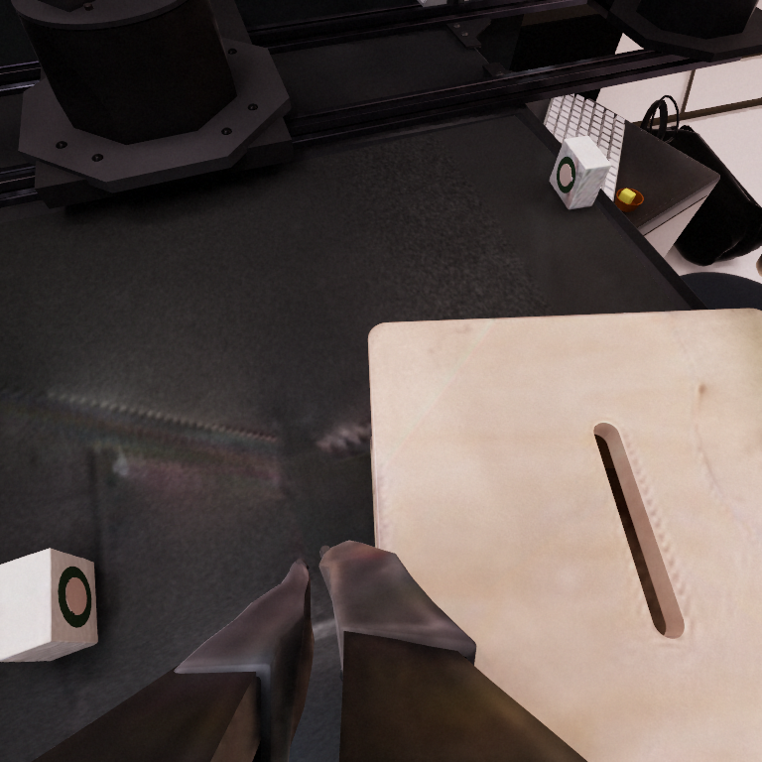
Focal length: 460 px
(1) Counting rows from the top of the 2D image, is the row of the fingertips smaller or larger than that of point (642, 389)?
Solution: larger
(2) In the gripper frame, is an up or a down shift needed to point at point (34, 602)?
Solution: down
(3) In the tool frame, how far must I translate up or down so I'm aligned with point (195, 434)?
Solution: down by 43 mm
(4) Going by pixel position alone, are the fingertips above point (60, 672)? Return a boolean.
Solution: true
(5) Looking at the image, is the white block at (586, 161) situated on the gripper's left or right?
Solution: right
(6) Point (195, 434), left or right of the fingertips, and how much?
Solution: left by 95 mm
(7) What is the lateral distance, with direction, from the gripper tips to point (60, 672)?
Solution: left by 132 mm
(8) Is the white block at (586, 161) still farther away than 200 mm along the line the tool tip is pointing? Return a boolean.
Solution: true
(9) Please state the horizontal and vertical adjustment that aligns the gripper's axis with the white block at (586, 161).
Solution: right by 158 mm, up by 121 mm
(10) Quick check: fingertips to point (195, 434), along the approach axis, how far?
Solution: 180 mm
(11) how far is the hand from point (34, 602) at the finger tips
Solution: 176 mm
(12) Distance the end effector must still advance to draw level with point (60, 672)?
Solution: 98 mm
